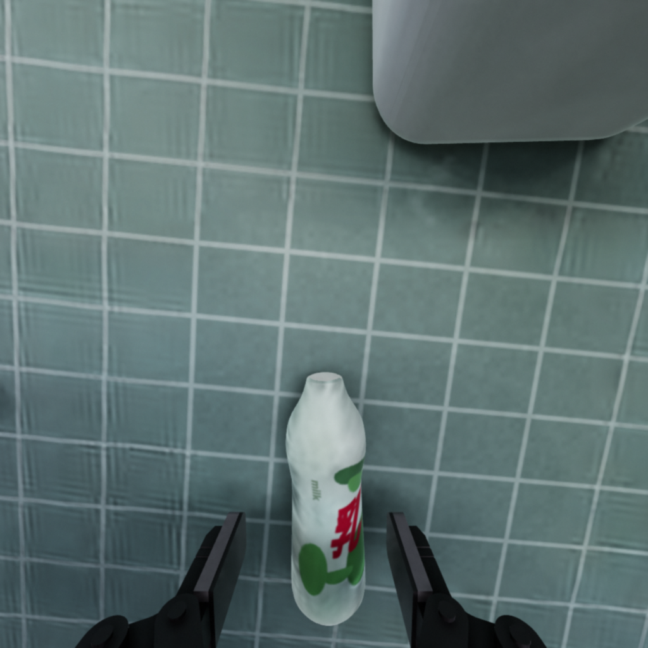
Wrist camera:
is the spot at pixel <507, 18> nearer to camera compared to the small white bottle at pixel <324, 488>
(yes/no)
Yes.
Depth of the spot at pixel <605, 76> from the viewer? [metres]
It's roughly 0.093 m from the lens.
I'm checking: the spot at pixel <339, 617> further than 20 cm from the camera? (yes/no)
No.
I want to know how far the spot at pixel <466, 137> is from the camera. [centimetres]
Roughly 12.9 cm from the viewpoint.
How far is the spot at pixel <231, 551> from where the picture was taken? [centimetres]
Depth: 11.2 cm.
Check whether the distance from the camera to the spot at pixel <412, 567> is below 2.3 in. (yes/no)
No.
